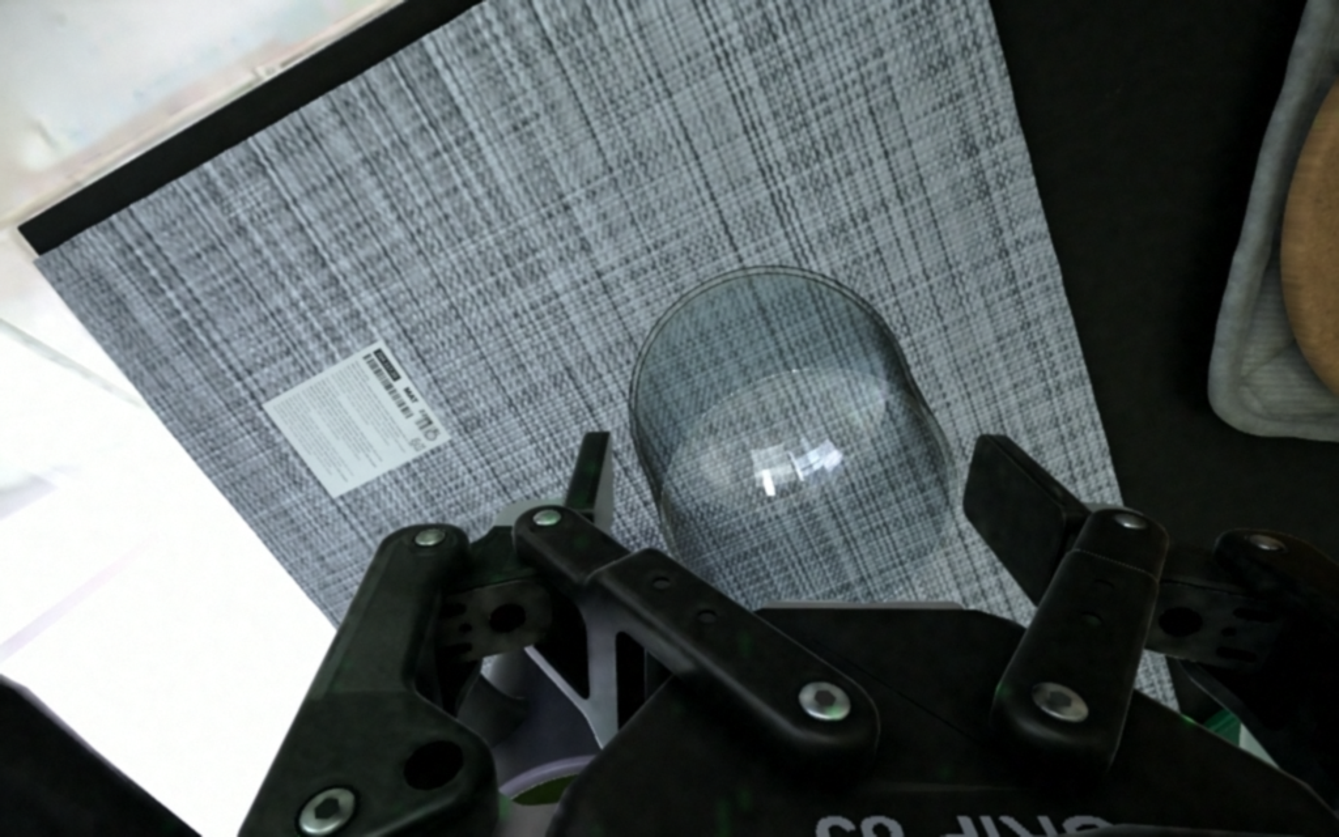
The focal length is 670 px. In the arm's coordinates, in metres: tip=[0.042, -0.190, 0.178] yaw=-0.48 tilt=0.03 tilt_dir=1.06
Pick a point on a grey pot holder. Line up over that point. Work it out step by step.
Grey pot holder: at (1241, 390)
Spot straight below the gripper: (745, 358)
Offset right in the picture ~ 0.185 m
Offset up in the picture ~ -0.009 m
Picture right, in the arm's axes = (cos(yaw), sin(yaw)) = (cos(-0.48), sin(-0.48)) = (0.887, -0.462)
Picture up, in the arm's axes = (-sin(yaw), cos(yaw)) = (0.462, 0.887)
Move = offset right * picture right + offset up * picture up = 0.185 * (0.887, -0.462) + (-0.009) * (0.462, 0.887) = (0.160, -0.093) m
Goal = tip + move = (0.042, -0.190) + (0.160, -0.093) = (0.202, -0.283) m
Length of the move = sqrt(0.160**2 + (-0.093)**2) = 0.185 m
Already lined up (within 0.02 m)? 0.185 >= 0.02, so no
